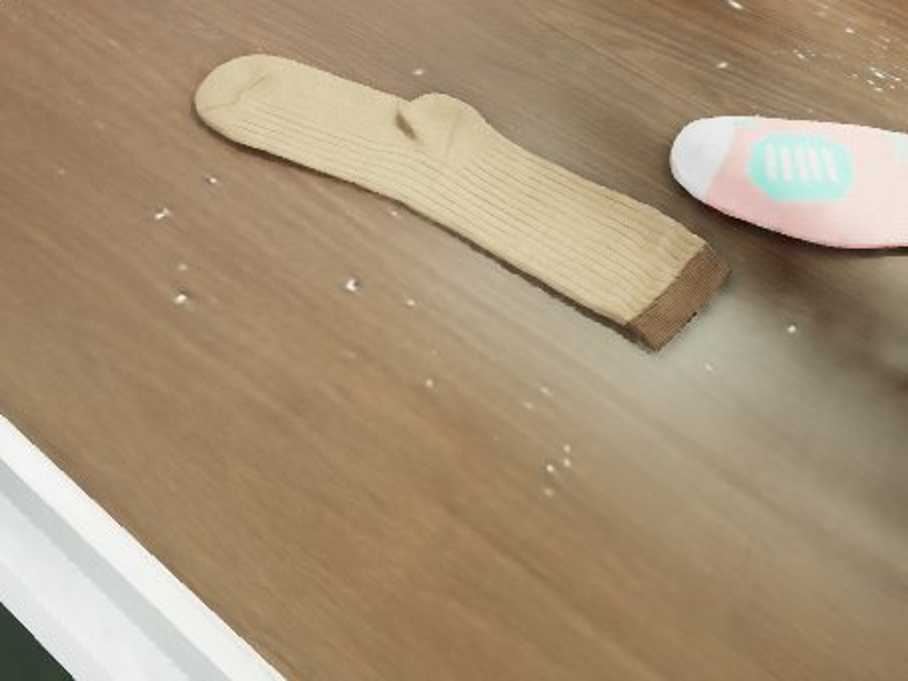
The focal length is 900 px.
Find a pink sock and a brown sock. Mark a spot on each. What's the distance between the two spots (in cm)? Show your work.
Pink sock: at (836, 179), depth ≈ 51.2 cm
Brown sock: at (522, 203), depth ≈ 49.8 cm
Offset across the image ≈ 18.1 cm
Depth offset = 51.2 − 49.8 = 1.4 cm
Total distance = √(offset across the image² + depth offset²) = √(18.1² + 1.4²) = 18.2 cm
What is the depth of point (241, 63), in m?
0.556
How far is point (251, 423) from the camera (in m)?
0.414
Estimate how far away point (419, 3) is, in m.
0.608
